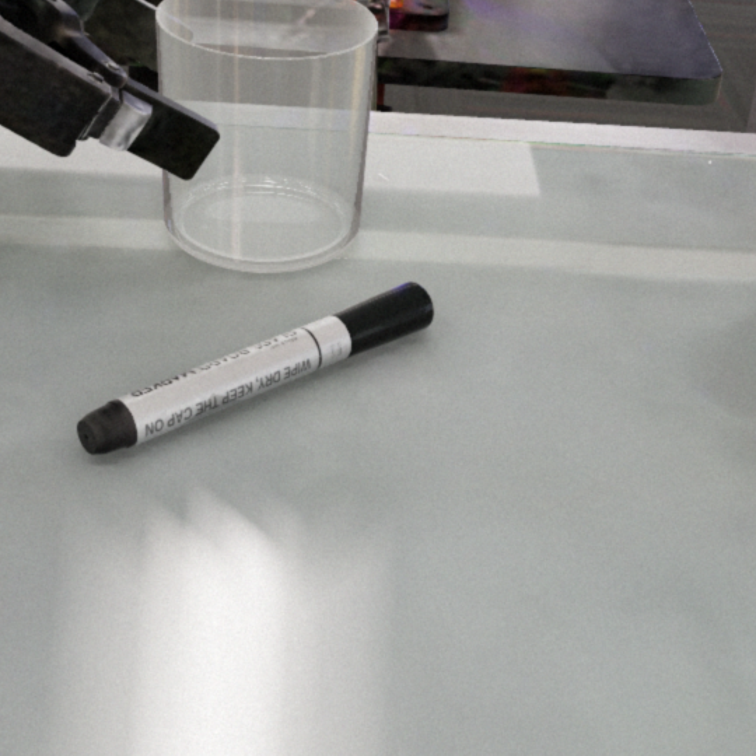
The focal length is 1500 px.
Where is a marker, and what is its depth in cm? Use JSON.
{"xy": [240, 371], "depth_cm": 48.8}
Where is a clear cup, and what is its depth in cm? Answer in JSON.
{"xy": [248, 199], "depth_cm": 55.0}
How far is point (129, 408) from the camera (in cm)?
46.3
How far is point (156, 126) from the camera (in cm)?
50.8
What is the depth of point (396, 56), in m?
0.812
